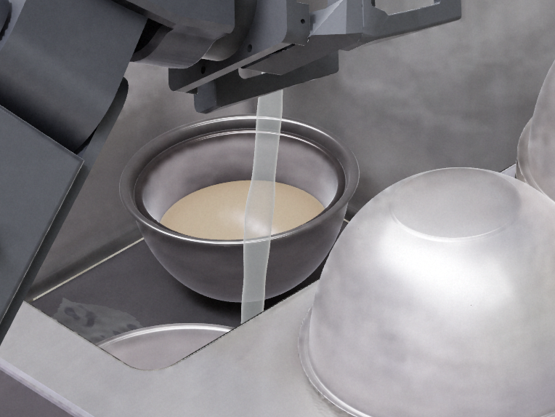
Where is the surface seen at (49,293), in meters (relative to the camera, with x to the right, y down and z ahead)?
(-0.163, 0.061, 2.166)

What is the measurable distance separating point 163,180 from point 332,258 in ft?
2.204

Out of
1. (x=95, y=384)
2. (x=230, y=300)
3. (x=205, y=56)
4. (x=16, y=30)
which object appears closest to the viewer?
(x=16, y=30)

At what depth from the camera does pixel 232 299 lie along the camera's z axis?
2114 mm

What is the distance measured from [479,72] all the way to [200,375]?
0.591 m

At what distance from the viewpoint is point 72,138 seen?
1.350 meters

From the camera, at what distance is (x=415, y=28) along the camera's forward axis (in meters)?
1.419

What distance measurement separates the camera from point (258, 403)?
4.904 ft

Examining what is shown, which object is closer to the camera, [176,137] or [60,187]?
[60,187]

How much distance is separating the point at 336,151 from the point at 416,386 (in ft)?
2.312

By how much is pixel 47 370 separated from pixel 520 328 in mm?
247

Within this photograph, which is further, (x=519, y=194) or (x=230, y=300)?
(x=230, y=300)

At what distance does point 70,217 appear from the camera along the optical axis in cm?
217.6

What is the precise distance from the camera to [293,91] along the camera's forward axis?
2.225m

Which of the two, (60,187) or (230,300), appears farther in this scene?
(230,300)

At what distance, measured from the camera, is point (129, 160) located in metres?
2.146

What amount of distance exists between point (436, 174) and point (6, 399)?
24.4cm

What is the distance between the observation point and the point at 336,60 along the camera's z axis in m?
1.528

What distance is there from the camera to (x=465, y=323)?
144.7 centimetres

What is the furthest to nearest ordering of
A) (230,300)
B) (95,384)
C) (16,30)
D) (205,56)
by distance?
1. (230,300)
2. (95,384)
3. (205,56)
4. (16,30)

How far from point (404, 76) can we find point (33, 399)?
0.676 m

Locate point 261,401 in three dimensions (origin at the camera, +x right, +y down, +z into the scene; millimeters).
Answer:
(-8, 95, 1496)

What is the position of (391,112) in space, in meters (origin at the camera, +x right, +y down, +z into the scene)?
(0.081, -0.068, 2.146)
